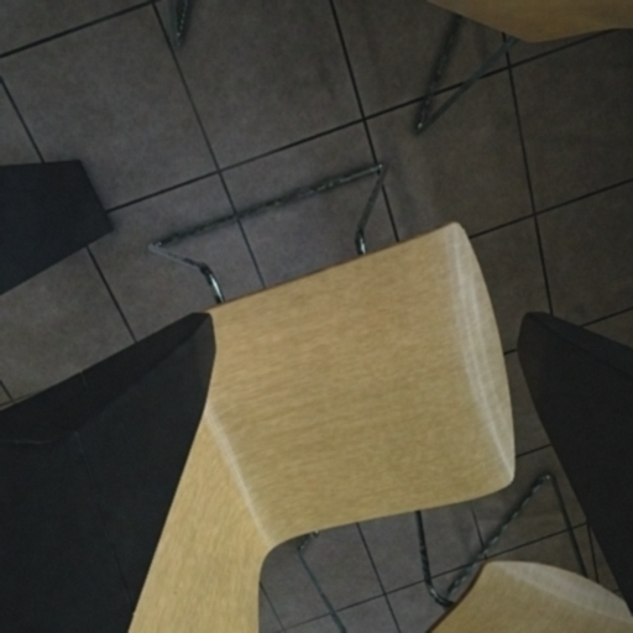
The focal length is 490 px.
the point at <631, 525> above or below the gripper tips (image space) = Below.
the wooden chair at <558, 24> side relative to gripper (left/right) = Right.
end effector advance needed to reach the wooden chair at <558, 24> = 39.0 cm.
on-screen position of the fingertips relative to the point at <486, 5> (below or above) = Below.
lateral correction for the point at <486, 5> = Right.
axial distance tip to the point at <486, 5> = 38.1 cm.
